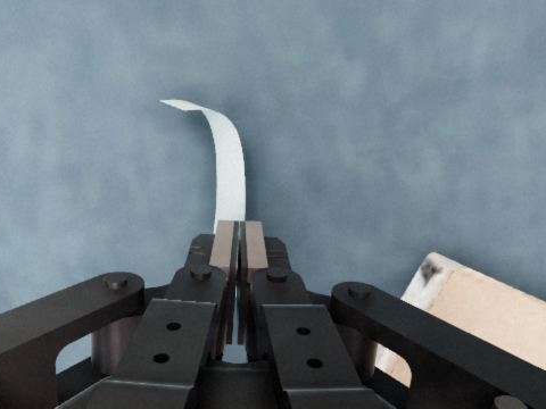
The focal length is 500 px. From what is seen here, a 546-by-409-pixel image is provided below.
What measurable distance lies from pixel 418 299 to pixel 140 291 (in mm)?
110

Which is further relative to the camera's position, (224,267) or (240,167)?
(240,167)

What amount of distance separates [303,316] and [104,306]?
0.04m

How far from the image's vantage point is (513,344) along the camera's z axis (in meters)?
0.19

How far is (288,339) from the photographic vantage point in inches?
3.28

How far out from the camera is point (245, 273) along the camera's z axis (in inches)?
4.83

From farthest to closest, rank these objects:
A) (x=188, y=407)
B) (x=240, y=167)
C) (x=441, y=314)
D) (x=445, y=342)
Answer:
(x=441, y=314)
(x=240, y=167)
(x=445, y=342)
(x=188, y=407)

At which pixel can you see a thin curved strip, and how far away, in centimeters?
(229, 136), 15.2 centimeters

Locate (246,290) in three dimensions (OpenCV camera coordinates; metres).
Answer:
(-0.007, 0.021, 0.124)

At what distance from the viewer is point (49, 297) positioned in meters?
0.10

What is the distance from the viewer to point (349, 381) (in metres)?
0.07

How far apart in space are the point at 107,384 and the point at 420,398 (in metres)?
0.06

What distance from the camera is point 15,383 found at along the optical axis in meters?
0.09

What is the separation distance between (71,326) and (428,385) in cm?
6.7

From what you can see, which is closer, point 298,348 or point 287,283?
point 298,348

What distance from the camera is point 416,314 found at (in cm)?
10.5

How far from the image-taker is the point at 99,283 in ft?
0.35

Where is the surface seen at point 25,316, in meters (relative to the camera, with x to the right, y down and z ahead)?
(-0.047, 0.021, 0.093)
